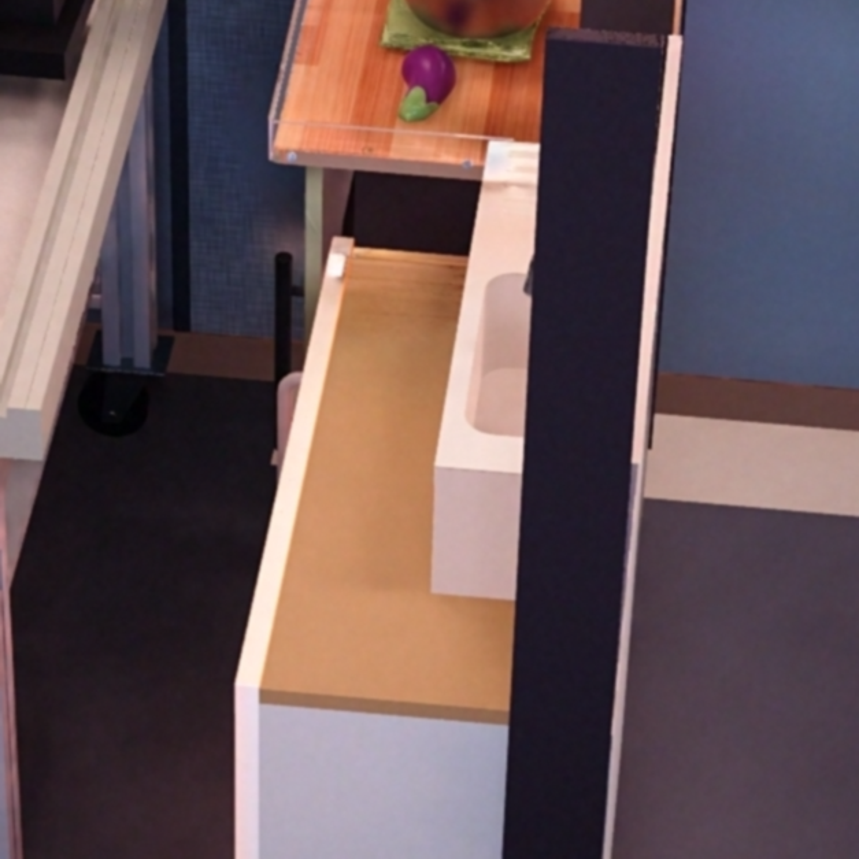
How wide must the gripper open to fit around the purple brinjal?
0.1 feet

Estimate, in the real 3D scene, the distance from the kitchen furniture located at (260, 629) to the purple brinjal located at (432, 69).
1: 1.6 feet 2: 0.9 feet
1: 1.6 feet

